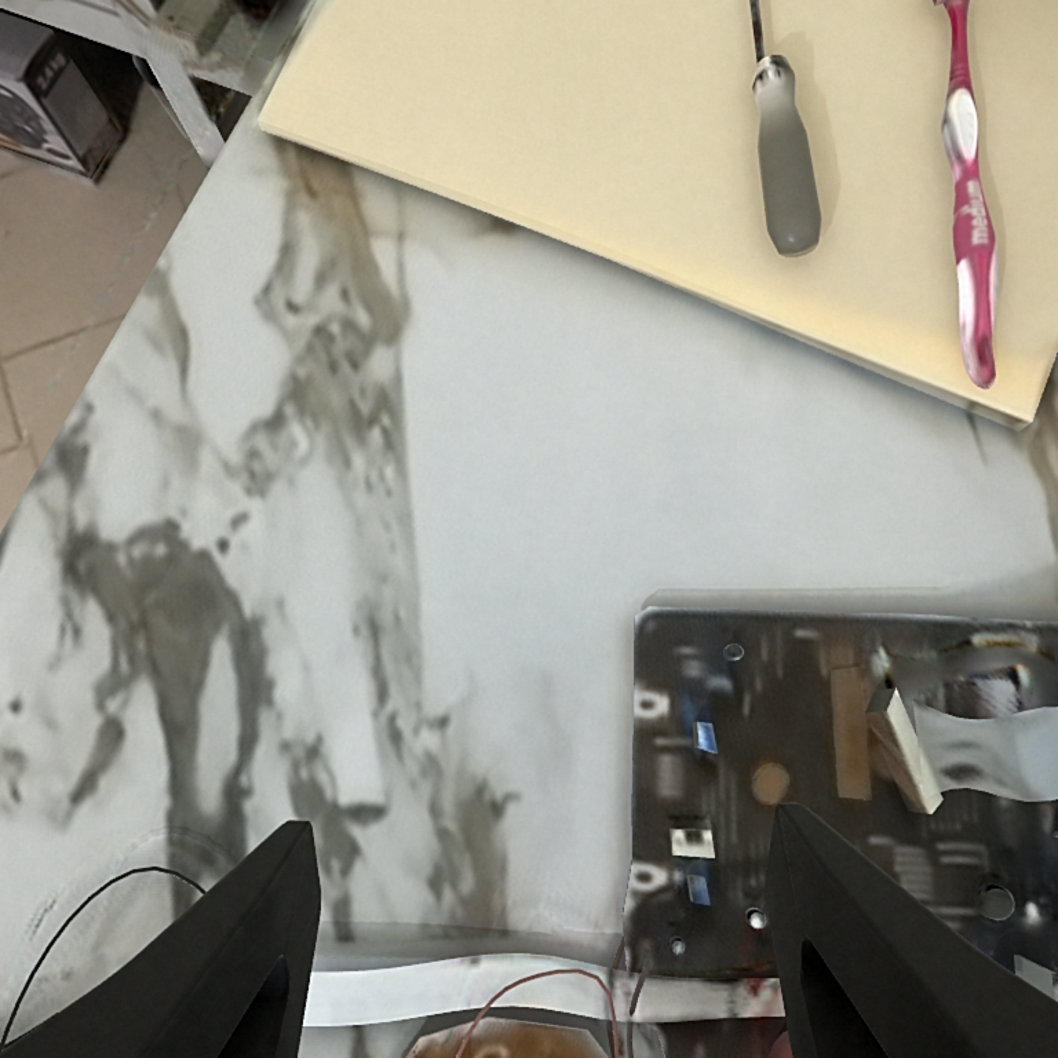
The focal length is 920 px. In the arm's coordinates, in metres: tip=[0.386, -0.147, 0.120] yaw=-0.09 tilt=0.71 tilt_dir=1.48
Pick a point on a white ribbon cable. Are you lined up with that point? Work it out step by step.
White ribbon cable: at (334, 1004)
Where the gripper would land if lowered vertically: (541, 805)
Gap right in the image ≈ -0.059 m
Gap up in the image ≈ -0.056 m
Image right, in the arm's axes = (cos(yaw), sin(yaw)) = (cos(-0.09), sin(-0.09)) = (0.996, -0.090)
Image up, in the arm's axes = (-sin(yaw), cos(yaw)) = (0.090, 0.996)
Move = gap right * image right + gap up * image up = -0.059 * (0.996, -0.090) + (-0.056) * (0.090, 0.996) = (-0.064, -0.050) m
Goal = tip + move = (0.386, -0.147) + (-0.064, -0.050) = (0.322, -0.197) m
Distance to move = sqrt((-0.064)^2 + (-0.050)^2) = 0.081 m
Lined up (within 0.02 m)? 0.081 >= 0.02, so no
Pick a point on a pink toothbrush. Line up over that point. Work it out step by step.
Pink toothbrush: at (981, 318)
Where the gripper would land if lowered vertically: (541, 805)
Gap right in the image ≈ 0.148 m
Gap up in the image ≈ 0.158 m
Image right, in the arm's axes = (cos(yaw), sin(yaw)) = (cos(-0.09), sin(-0.09)) = (0.996, -0.090)
Image up, in the arm's axes = (-sin(yaw), cos(yaw)) = (0.090, 0.996)
Move = gap right * image right + gap up * image up = 0.148 * (0.996, -0.090) + 0.158 * (0.090, 0.996) = (0.162, 0.144) m
Goal = tip + move = (0.386, -0.147) + (0.162, 0.144) = (0.548, -0.003) m
Distance to move = sqrt(0.162^2 + 0.144^2) = 0.217 m
Lined up already (within 0.02 m)? 0.217 >= 0.02, so no
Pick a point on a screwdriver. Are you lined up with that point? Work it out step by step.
Screwdriver: at (780, 117)
Where the gripper would land if lowered vertically: (541, 805)
Gap right in the image ≈ 0.084 m
Gap up in the image ≈ 0.234 m
Image right, in the arm's axes = (cos(yaw), sin(yaw)) = (cos(-0.09), sin(-0.09)) = (0.996, -0.090)
Image up, in the arm's axes = (-sin(yaw), cos(yaw)) = (0.090, 0.996)
Move = gap right * image right + gap up * image up = 0.084 * (0.996, -0.090) + 0.234 * (0.090, 0.996) = (0.105, 0.226) m
Goal = tip + move = (0.386, -0.147) + (0.105, 0.226) = (0.491, 0.079) m
Distance to move = sqrt(0.105^2 + 0.226^2) = 0.249 m
Lined up (within 0.02 m)? 0.249 >= 0.02, so no
